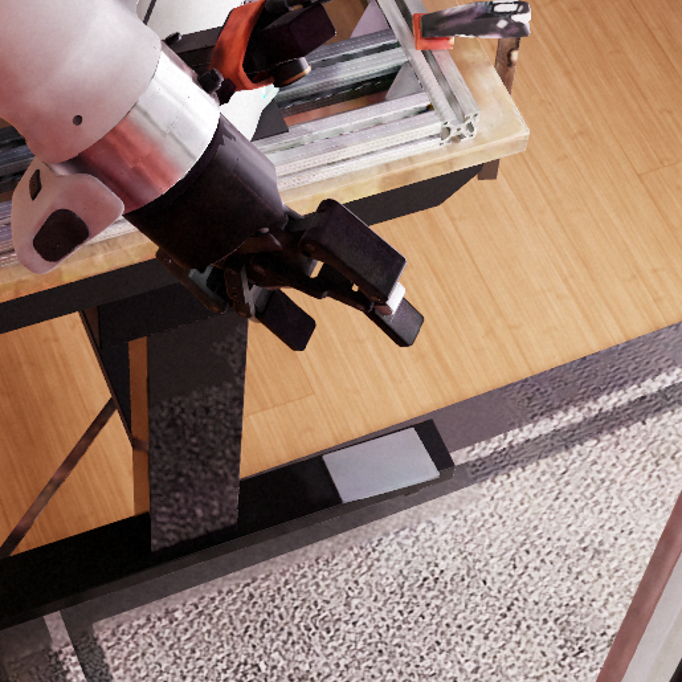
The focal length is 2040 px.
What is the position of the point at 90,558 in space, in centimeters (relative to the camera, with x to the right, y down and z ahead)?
(-27.5, 23.8, 225.6)

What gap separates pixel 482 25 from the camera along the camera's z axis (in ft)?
5.82

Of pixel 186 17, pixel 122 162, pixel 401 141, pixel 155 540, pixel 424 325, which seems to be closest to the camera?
pixel 122 162

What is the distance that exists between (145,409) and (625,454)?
76.6 centimetres

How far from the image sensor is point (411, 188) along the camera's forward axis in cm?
181.4

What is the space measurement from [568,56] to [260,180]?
187.5 cm

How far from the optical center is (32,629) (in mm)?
2363

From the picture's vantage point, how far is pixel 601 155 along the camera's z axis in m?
2.79

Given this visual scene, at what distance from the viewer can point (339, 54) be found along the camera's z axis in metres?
1.78

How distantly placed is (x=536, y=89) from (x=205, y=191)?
1849 millimetres

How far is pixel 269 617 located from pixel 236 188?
1.39m

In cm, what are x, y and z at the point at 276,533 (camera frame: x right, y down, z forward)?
(-7.3, 21.6, 230.6)

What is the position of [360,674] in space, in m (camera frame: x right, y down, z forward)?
(0.023, 0.384, 2.358)

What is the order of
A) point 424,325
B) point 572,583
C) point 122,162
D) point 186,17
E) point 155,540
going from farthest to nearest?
1. point 424,325
2. point 572,583
3. point 155,540
4. point 186,17
5. point 122,162

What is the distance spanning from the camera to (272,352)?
2.59m

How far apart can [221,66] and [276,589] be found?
4.627 feet

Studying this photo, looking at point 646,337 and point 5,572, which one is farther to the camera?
point 646,337

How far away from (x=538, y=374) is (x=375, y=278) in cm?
154.2

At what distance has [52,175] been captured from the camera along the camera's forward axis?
3.450 feet

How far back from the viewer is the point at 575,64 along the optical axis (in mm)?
2872

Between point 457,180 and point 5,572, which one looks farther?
point 5,572

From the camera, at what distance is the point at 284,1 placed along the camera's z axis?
106.4 centimetres

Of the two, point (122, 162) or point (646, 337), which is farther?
point (646, 337)
